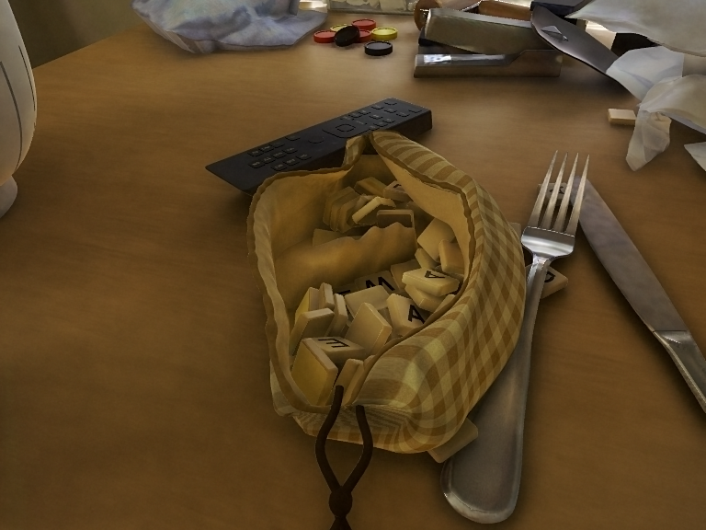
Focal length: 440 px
depth gap the silver knife located at 616,244 vs the fork located at 464,485 ... 9 centimeters
farther target (the tile located at 343,193, the checkered bag located at 433,389) ... the tile
sensor-to-surface at 356,434 distance ... 13 centimeters
3D distance between the fork located at 464,485 and the surface at 356,434 ... 5 centimeters
closer to camera (the surface at 344,179 vs the surface at 487,235) ... the surface at 487,235
